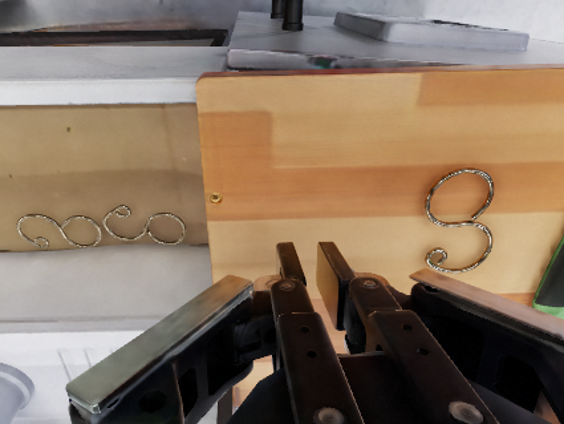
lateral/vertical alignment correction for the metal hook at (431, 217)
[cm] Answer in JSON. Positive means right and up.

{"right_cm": 7.7, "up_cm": 0.5}

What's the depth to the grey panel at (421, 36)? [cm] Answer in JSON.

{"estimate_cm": 26.8}

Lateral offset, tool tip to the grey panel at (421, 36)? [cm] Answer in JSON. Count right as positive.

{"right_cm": 10.1}

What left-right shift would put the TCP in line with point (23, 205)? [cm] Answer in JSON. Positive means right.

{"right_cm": -20.7}

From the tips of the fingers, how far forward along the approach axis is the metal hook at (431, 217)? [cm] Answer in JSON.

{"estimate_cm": 4.1}

